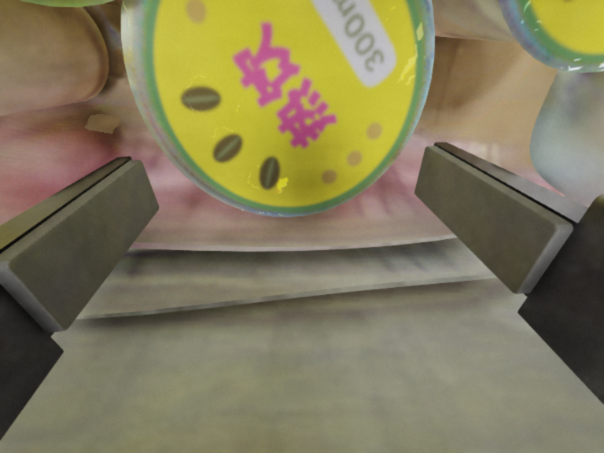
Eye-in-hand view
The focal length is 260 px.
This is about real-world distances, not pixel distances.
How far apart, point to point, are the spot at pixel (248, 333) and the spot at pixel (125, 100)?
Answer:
About 16.9 centimetres.
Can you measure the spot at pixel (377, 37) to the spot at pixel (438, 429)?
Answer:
11.5 centimetres
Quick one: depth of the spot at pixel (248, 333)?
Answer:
That's 9.7 centimetres.
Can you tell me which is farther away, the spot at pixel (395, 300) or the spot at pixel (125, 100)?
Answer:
The spot at pixel (125, 100) is deeper.
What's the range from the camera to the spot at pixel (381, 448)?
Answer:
Close to 7.1 centimetres.
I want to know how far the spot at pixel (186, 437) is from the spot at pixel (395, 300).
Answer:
Estimated: 9.1 centimetres.
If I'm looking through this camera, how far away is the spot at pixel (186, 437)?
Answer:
Roughly 6.9 centimetres.
